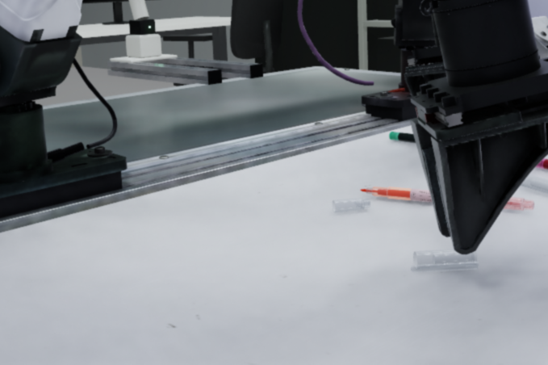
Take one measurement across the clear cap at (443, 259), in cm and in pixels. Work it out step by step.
Physical size: about 4.1 cm
Edges: (414, 261), (476, 258)
Size in pixels = sqrt((476 - 414)^2 + (261 - 258)^2) = 62 px
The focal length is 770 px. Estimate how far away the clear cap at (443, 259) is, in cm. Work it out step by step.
Depth = focal length * physical size / size in pixels = 770 * 4.1 / 62 = 50.9 cm
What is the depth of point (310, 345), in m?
0.406
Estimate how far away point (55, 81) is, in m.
0.676
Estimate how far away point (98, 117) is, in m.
1.114
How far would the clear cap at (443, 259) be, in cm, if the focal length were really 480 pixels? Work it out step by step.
Depth = focal length * physical size / size in pixels = 480 * 4.1 / 62 = 31.7 cm
